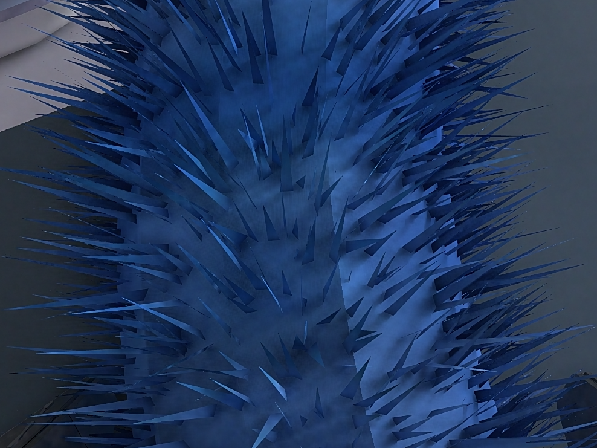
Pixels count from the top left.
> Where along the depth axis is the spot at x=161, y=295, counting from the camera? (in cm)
9.5 centimetres
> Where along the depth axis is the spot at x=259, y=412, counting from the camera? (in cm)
8.6 centimetres
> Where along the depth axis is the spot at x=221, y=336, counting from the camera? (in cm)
8.8 centimetres
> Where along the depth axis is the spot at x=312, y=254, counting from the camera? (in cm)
8.6 centimetres
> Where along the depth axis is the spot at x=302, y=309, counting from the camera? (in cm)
8.5 centimetres
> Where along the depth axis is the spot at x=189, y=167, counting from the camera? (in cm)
8.6 centimetres
